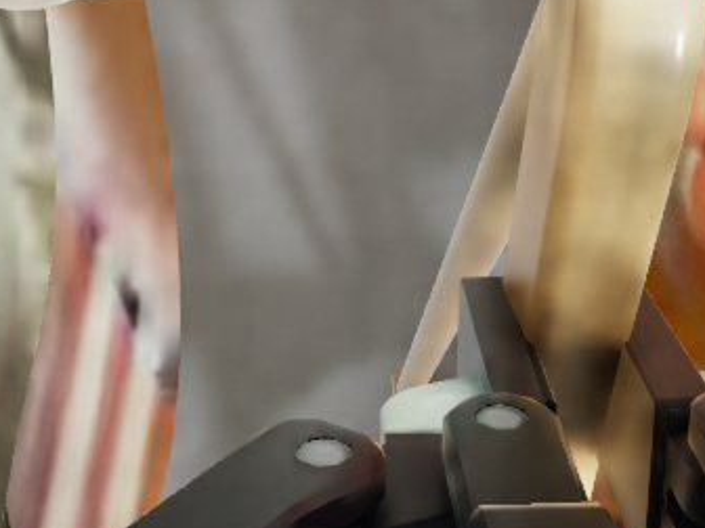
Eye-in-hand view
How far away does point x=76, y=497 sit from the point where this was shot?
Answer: Roughly 354 mm
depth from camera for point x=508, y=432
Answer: Roughly 124 mm
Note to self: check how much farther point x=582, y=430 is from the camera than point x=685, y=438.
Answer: Roughly 26 mm
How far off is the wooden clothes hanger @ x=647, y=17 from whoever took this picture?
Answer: Roughly 118 mm
